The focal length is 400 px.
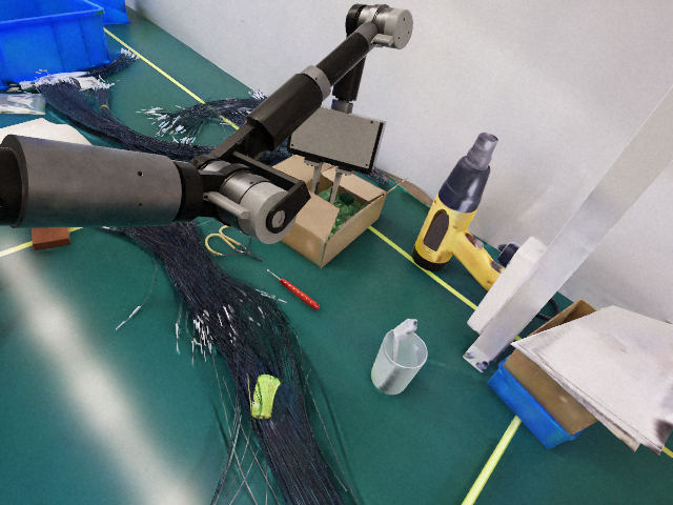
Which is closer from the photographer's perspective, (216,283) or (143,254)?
(216,283)

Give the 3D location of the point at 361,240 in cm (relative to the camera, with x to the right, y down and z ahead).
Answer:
(5.1, -2.5, 81.9)

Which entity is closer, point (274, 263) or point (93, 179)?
point (93, 179)

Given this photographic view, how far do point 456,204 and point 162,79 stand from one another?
3.158 feet

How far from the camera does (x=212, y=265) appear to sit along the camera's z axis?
0.679 metres

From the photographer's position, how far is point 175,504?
1.460 ft

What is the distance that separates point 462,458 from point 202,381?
0.370m

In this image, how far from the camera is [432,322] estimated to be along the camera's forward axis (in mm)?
700

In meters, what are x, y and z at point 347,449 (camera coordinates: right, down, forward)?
(0.014, 0.258, 0.521)

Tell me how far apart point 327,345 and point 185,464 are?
249mm

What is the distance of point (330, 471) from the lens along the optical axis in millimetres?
498

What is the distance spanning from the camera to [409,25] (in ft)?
1.892

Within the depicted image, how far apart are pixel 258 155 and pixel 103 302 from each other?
34.0cm

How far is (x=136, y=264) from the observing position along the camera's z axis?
0.670 metres

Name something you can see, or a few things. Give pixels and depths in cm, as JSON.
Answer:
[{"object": "white rectangular block", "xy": [522, 258], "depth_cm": 54.7}]

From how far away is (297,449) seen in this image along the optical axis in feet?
1.607

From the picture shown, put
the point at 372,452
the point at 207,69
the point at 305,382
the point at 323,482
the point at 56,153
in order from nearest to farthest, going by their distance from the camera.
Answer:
1. the point at 56,153
2. the point at 323,482
3. the point at 372,452
4. the point at 305,382
5. the point at 207,69

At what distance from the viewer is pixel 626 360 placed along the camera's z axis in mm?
538
